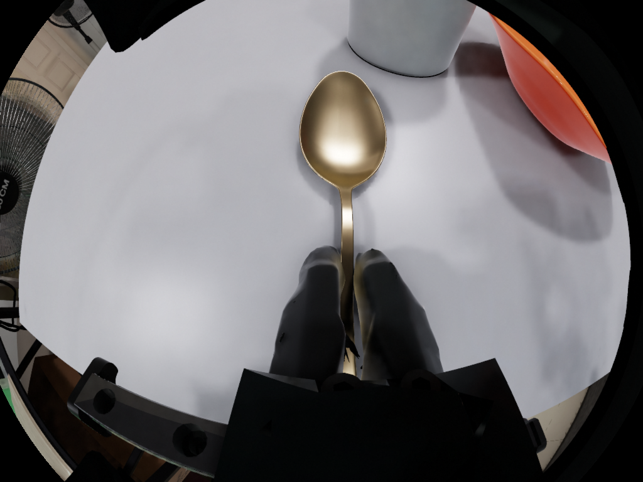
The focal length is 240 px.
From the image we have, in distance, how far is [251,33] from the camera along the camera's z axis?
0.485 feet

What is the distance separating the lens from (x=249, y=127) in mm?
129

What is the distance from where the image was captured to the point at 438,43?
0.099 m

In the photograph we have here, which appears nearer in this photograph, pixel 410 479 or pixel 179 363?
pixel 410 479

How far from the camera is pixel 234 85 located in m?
0.136

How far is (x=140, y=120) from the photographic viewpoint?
13.8 cm

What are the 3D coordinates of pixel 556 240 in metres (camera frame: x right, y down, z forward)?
(0.158, -0.001, 0.109)

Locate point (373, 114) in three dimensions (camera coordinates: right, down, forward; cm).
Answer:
(2.8, -6.8, 11.6)

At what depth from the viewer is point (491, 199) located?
115 millimetres

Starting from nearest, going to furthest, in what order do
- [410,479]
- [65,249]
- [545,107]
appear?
1. [410,479]
2. [545,107]
3. [65,249]

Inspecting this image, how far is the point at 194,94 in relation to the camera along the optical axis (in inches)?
5.41

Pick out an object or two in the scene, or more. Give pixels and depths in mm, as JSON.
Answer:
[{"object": "gold spoon", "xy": [336, 142], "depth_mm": 119}]

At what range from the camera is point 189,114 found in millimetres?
134

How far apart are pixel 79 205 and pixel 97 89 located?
0.544 feet

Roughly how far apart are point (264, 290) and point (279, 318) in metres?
0.015

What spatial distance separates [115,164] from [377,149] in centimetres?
18.7

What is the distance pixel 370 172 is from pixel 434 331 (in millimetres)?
85

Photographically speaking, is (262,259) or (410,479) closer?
(410,479)
